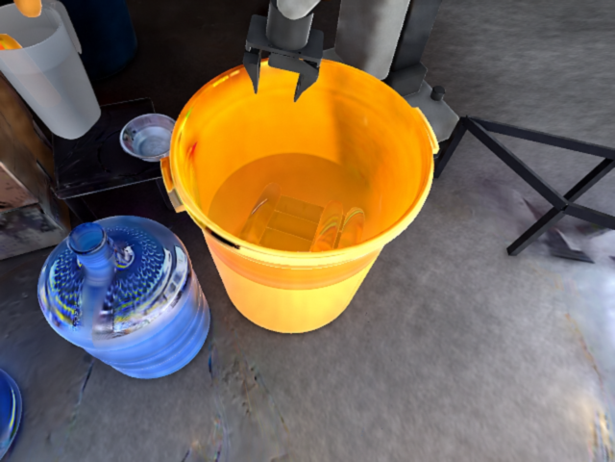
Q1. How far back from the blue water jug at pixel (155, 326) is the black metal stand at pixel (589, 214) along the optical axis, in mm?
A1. Estimated 268 millimetres.

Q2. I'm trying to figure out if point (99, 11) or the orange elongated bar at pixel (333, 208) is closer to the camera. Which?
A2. The nearer one is the orange elongated bar at pixel (333, 208).

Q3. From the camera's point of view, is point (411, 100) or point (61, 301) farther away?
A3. That's point (411, 100).

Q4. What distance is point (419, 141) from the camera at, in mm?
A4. 693 millimetres from the camera.

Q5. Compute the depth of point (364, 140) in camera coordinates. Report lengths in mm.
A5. Maybe 853 millimetres.

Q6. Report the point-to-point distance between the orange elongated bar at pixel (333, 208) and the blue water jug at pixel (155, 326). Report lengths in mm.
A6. ~495 millimetres

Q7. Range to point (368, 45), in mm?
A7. Around 966 millimetres.

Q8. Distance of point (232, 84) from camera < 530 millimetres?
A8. no

